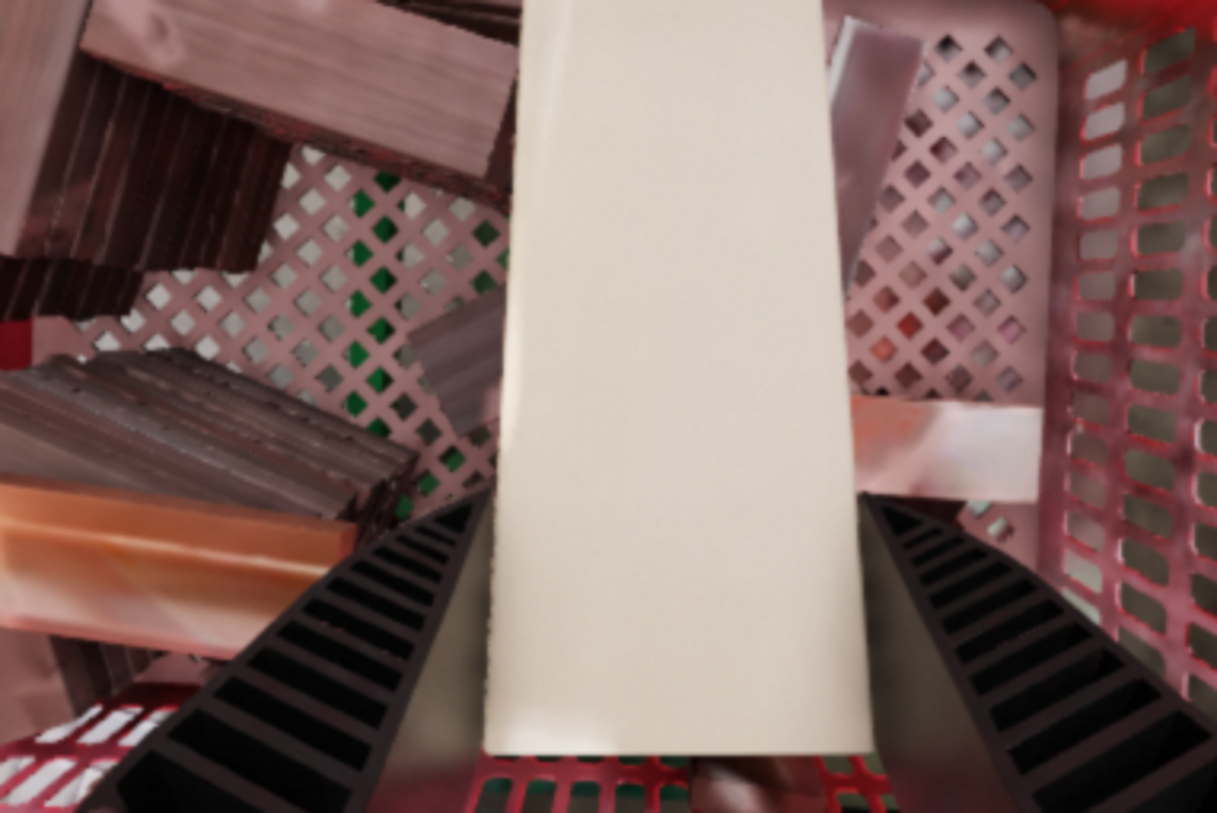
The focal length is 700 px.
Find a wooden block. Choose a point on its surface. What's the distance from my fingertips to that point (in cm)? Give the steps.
Where the fingertips would meet: at (674, 547), depth: about 10.0 cm
Wooden block: at (148, 553), depth: about 23.0 cm
Forward = object depth - fingertip depth = 23.0 - 10.0 = 13.0 cm
Right of the fingertips: about -16.8 cm
Down from the fingertips: about 4.7 cm
Distance = sqrt(forward^2 + right^2 + down^2) = sqrt(13.0^2 + (-16.8)^2 + 4.7^2) = 21.8 cm
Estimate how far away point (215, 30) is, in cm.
24.0
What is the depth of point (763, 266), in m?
0.098
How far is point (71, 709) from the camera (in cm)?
30.6
